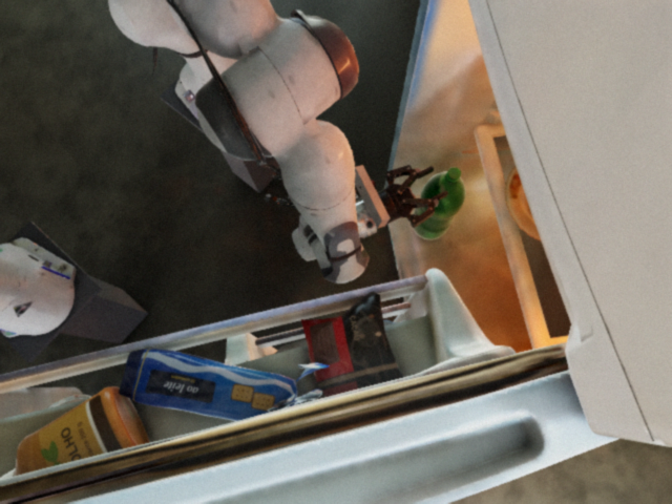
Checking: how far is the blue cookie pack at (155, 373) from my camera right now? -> 16.0 in
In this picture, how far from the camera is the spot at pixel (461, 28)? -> 29.1 in
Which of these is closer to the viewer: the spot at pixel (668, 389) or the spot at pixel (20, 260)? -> the spot at pixel (668, 389)
